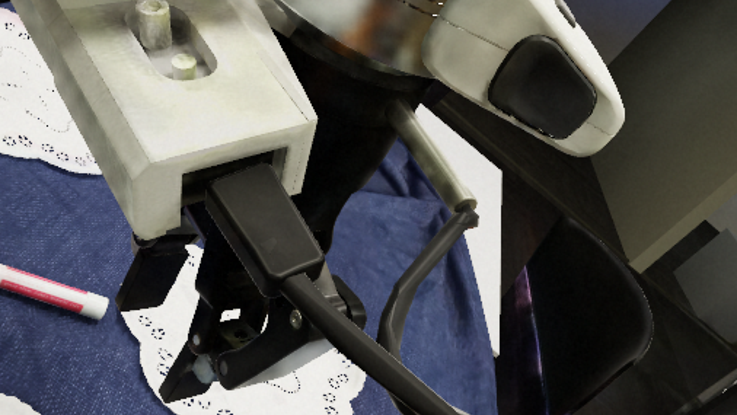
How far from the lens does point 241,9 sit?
0.158m

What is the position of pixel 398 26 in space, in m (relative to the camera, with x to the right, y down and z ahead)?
(0.008, -0.047, 0.182)

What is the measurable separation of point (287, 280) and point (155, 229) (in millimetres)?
29

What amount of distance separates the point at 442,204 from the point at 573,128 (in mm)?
995

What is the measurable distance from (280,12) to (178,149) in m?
0.074

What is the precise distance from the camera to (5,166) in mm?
622

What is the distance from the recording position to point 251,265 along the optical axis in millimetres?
124

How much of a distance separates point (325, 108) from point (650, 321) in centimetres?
125.9

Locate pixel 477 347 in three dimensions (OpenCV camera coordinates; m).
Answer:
(0.146, 0.188, 0.927)

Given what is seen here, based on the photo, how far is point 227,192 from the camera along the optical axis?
0.423 ft

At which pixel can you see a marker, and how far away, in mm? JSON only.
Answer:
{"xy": [92, 303], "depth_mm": 547}

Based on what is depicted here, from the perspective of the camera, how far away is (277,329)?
0.232 m

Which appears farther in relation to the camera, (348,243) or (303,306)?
(348,243)

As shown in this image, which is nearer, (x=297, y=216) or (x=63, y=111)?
(x=297, y=216)

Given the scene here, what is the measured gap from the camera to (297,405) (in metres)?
0.629

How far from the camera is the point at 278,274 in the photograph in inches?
4.77

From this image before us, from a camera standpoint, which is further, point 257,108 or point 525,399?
point 525,399

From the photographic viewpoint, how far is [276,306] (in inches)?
9.16
